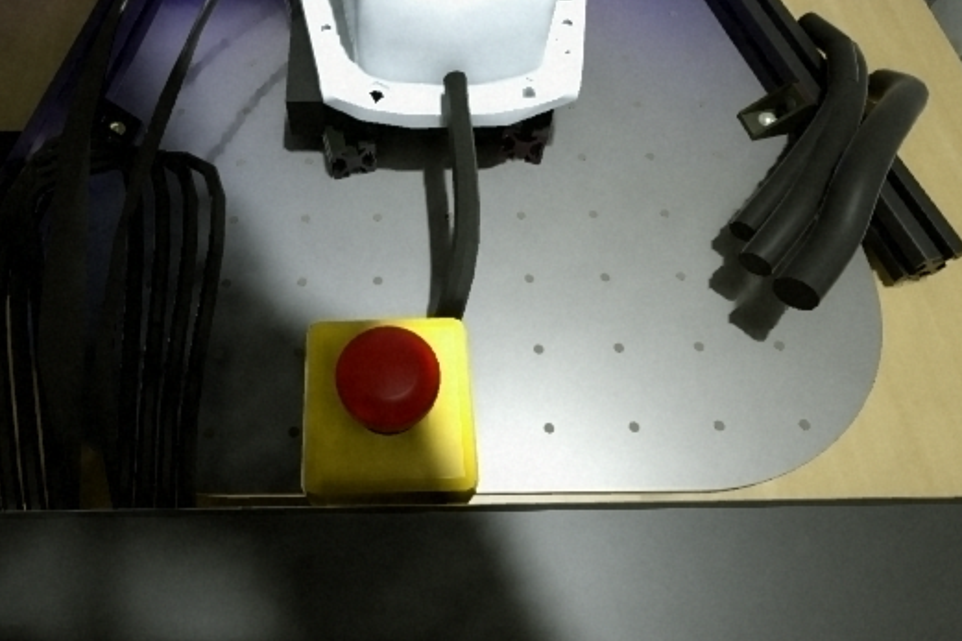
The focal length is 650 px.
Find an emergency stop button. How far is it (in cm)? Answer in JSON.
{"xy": [408, 416], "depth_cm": 22.4}
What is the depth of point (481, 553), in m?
0.212
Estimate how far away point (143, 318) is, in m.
0.340
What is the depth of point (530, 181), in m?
0.379
